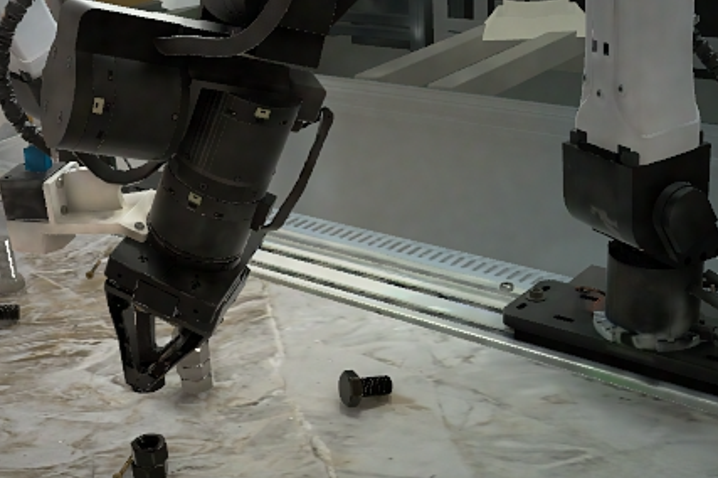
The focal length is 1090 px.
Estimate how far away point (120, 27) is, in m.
0.512
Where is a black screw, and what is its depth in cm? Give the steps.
Location: (352, 396)
Edges: (338, 388), (393, 388)
Apparent span = 393 − 338 = 55 px
Physical span ≈ 3.7 cm
Distance from the camera = focal length × physical span / apparent span = 1090 × 3.7 / 55 = 73.3 cm
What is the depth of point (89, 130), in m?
0.515
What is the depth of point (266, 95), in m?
0.547
